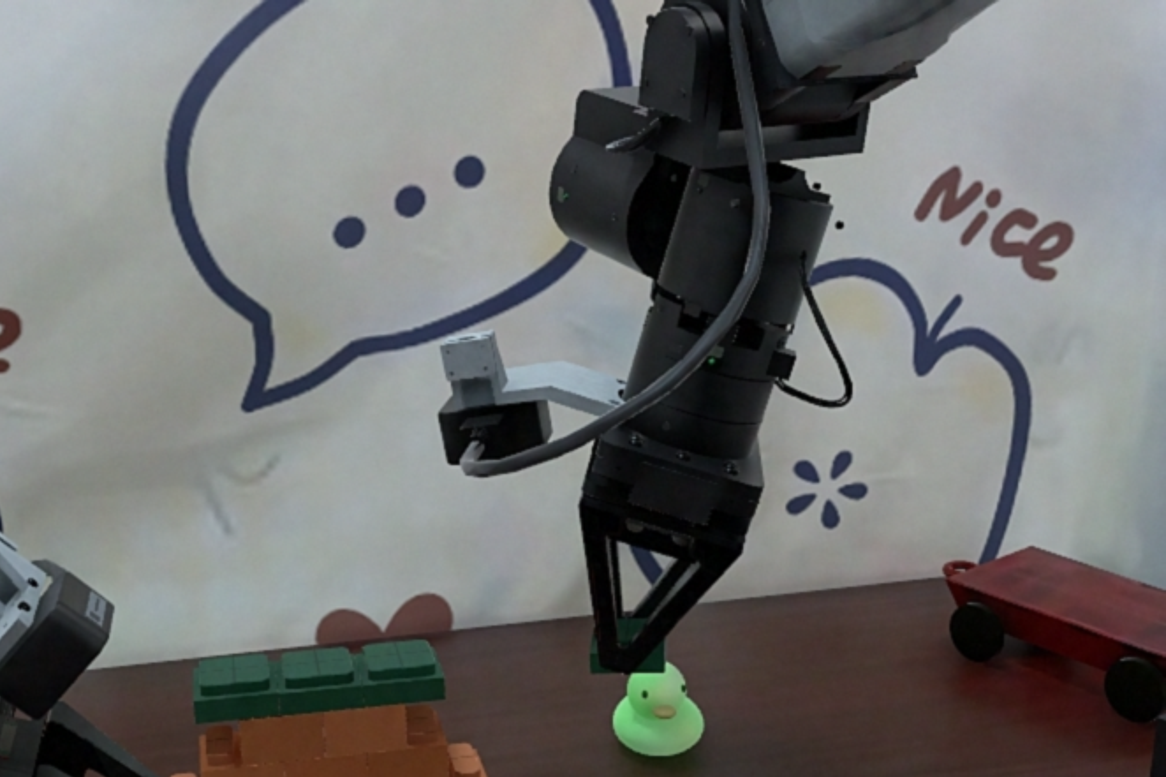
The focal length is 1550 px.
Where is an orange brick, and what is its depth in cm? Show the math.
Pixel: (379, 721)
Edges: (324, 734), (406, 725)
Size in the image = √((406 − 324)² + (734 − 725)²) = 82 px
True size ≈ 3.1 cm
Distance from the camera = focal length × true size / size in the image = 1550 × 3.1 / 82 = 58.6 cm
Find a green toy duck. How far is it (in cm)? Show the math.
Pixel: (650, 698)
Edges: (616, 733), (687, 697)
Size in the image = √((687 − 616)² + (733 − 697)²) = 80 px
True size ≈ 4.0 cm
Distance from the camera = focal length × true size / size in the image = 1550 × 4.0 / 80 = 77.5 cm
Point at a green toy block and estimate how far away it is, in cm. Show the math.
Pixel: (215, 695)
Edges: (194, 692), (276, 683)
Size in the image = √((276 − 194)² + (692 − 683)²) = 82 px
True size ≈ 3.1 cm
Distance from the camera = focal length × true size / size in the image = 1550 × 3.1 / 82 = 58.6 cm
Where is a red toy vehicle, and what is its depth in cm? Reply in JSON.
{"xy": [1018, 599], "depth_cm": 83.6}
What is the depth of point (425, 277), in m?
0.880
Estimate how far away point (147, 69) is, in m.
0.751
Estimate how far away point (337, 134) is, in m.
0.809
